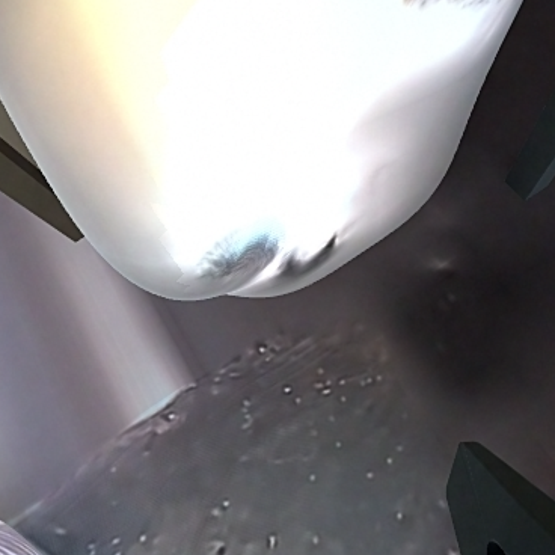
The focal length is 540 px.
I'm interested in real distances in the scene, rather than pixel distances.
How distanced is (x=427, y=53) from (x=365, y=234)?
295mm

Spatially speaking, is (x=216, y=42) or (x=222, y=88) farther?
(x=222, y=88)

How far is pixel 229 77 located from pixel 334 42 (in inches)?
3.04

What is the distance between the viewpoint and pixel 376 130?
0.531 metres

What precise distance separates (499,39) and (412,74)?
0.104 meters

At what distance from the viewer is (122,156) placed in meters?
0.329

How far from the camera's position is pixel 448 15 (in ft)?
1.350

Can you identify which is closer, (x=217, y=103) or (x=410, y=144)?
(x=217, y=103)

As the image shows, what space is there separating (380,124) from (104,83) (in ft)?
1.015

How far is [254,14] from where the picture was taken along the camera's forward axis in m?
0.278

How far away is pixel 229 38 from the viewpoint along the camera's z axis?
282mm

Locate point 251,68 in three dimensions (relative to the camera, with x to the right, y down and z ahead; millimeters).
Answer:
(-16, -121, 303)

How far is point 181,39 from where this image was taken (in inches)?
10.77

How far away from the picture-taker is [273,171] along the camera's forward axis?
0.414 m

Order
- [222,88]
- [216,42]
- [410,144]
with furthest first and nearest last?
[410,144]
[222,88]
[216,42]

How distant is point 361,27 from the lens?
1.127 feet

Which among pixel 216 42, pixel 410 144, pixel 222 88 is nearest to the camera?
pixel 216 42

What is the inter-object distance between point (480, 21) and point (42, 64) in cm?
34.2

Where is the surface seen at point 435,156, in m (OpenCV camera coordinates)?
(0.181, -0.143, 0.637)

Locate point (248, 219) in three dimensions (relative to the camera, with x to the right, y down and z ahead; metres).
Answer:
(-0.025, -0.049, 0.443)

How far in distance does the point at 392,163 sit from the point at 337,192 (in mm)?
70

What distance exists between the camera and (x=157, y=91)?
0.292 metres
